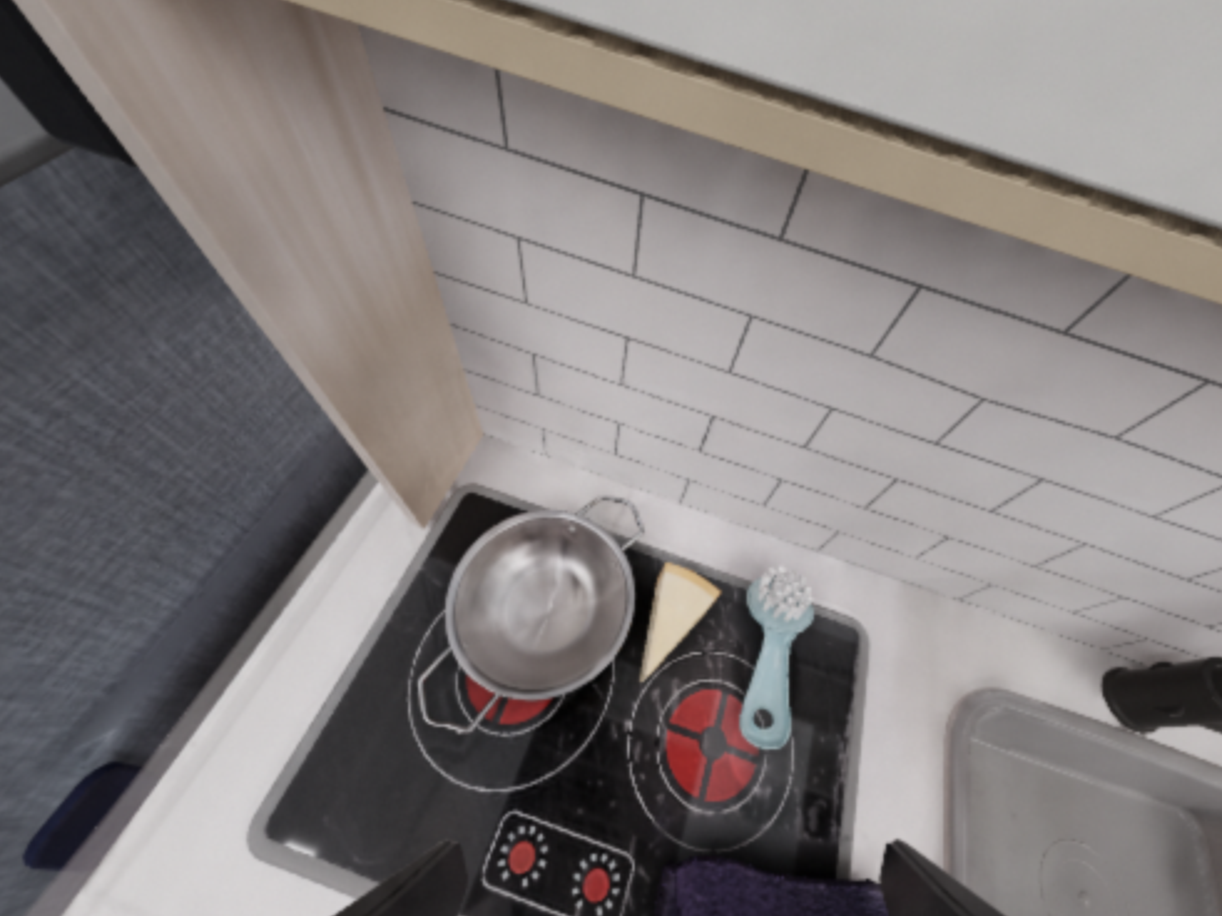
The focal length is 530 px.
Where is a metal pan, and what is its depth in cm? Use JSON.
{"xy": [526, 603], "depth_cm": 30.8}
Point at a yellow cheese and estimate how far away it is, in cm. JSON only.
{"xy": [675, 618], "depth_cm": 28.3}
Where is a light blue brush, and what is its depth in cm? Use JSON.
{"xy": [792, 608], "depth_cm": 30.1}
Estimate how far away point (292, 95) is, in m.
0.151
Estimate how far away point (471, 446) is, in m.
0.355
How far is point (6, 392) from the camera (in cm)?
20.9
